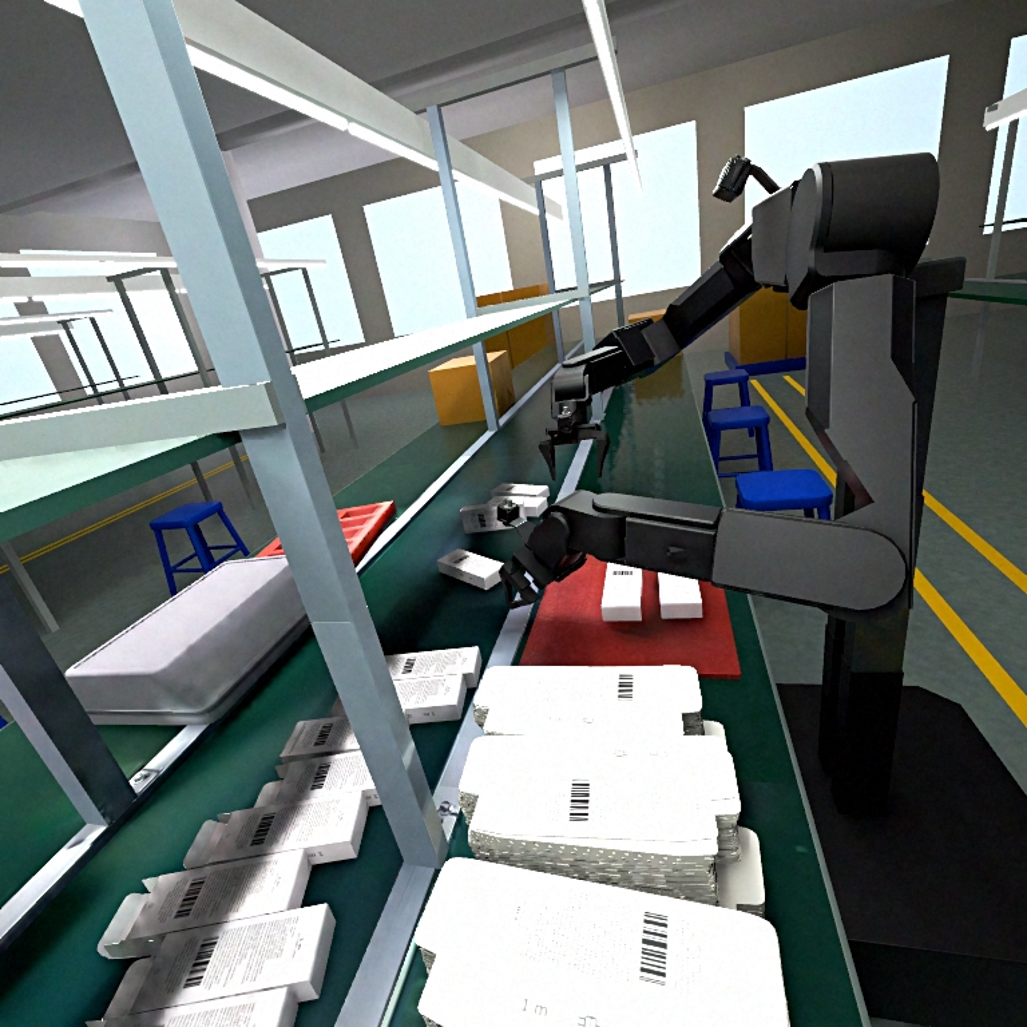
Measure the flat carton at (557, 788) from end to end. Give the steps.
Physical span ≈ 22.4 cm
Edge pixels: (460, 788), (736, 788)
Span in pixels = 736 - 460 = 276 px
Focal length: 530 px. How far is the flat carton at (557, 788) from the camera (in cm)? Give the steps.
Depth = focal length × physical span / span in pixels = 530 × 22.4 / 276 = 43.0 cm
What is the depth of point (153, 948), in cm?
51.1
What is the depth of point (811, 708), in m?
1.303
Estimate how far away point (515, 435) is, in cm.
218.0
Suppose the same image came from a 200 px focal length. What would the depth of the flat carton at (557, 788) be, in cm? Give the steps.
Depth = focal length × physical span / span in pixels = 200 × 22.4 / 276 = 16.2 cm
